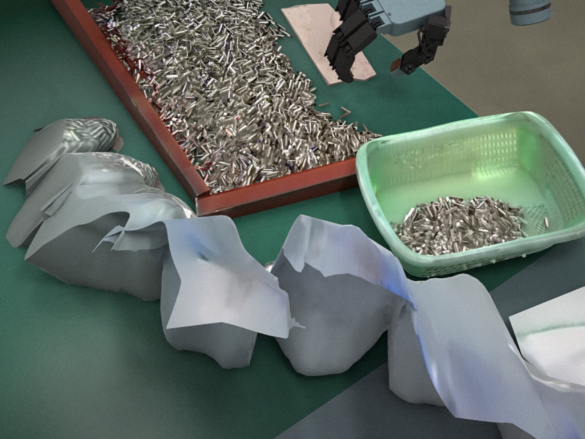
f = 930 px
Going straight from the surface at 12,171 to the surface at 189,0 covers 0.44 m.
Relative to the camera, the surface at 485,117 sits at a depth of 1.32 m.
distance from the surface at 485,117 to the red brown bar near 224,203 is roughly 0.39 m
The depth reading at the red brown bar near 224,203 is 1.26 m.
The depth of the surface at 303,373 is 1.12 m.
